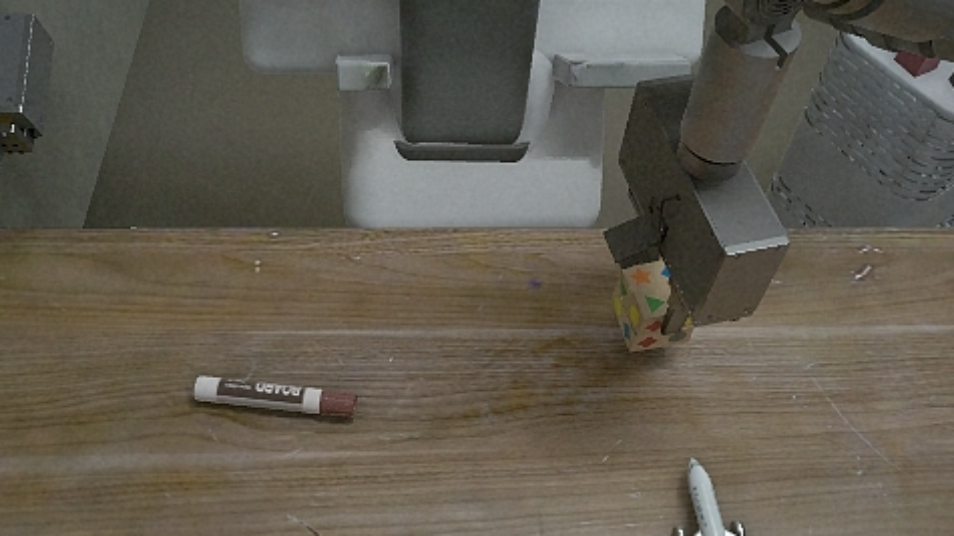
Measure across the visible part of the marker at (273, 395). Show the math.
Physical span ≈ 9.5 cm
Edge pixels: (195, 387), (318, 401)
Apparent span = √((318 - 195)² + (401 - 387)²) = 124 px
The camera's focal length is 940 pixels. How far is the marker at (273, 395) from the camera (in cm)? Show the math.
Depth = focal length · physical span / apparent span = 940 · 9.5 / 124 = 72.0 cm
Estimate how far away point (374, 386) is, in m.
0.748
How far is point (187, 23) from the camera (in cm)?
229.0
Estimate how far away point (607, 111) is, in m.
2.184
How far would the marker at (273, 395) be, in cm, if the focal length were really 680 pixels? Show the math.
Depth = focal length · physical span / apparent span = 680 · 9.5 / 124 = 52.1 cm
